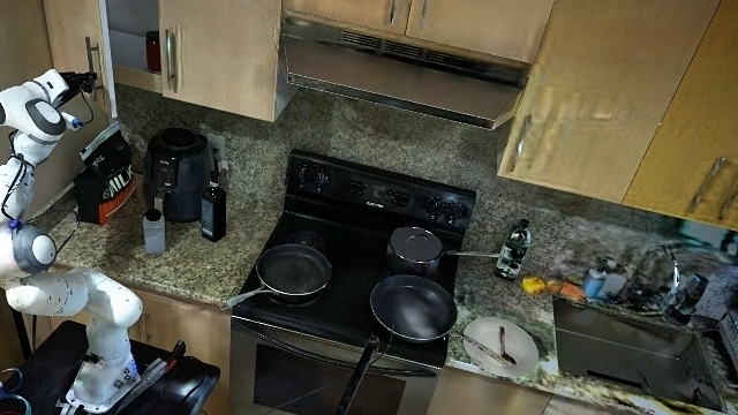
Distance (the whey protein bag near 98,186, the air fryer near 174,156)	0.31 m
Euclidean distance the point at 459,346 to the pot near 391,258	0.42 m
the point at 539,413 z distance from camera	2.18 m
the dark oil bottle near 209,213 camera range	2.30 m
range to the whey protein bag near 98,186	2.25 m
the air fryer near 174,156 observed depth	2.26 m
dist the point at 554,82 to the dark oil bottle near 209,213	1.35 m
depth of the point at 459,346	2.13 m
